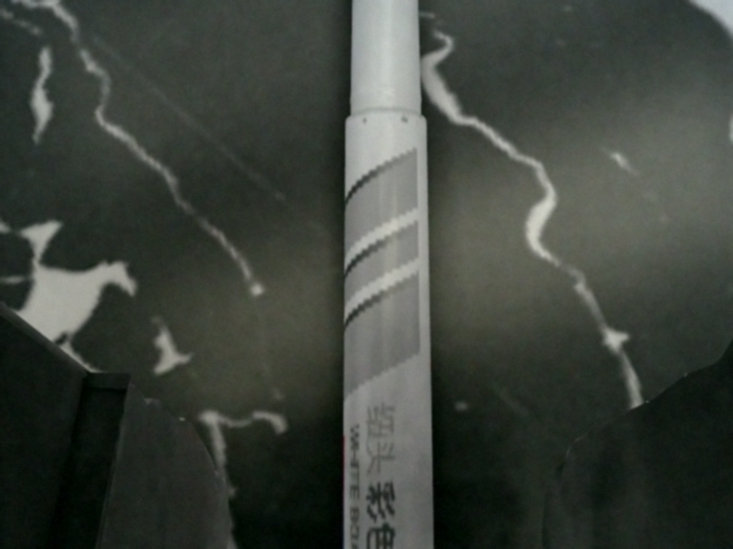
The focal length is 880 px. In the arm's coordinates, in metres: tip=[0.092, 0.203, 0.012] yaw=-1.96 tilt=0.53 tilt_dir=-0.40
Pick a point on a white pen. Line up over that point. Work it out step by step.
White pen: pixel (400, 262)
Going straight down, the gripper lands at: (395, 423)
Offset right in the image ~ 0.000 m
Offset up in the image ~ 0.017 m
Image right, in the arm's axes = (cos(yaw), sin(yaw)) = (cos(-1.96), sin(-1.96)) = (-0.379, -0.925)
Image up, in the arm's axes = (-sin(yaw), cos(yaw)) = (0.925, -0.379)
Move = offset right * image right + offset up * image up = 0.000 * (-0.379, -0.925) + 0.017 * (0.925, -0.379) = (0.016, -0.006) m
Target = tip + move = (0.092, 0.203) + (0.016, -0.006) = (0.108, 0.197) m
Length of the move = sqrt(0.016**2 + (-0.006)**2) = 0.017 m
Already lined up (within 0.02 m)? 0.017 < 0.02, so yes
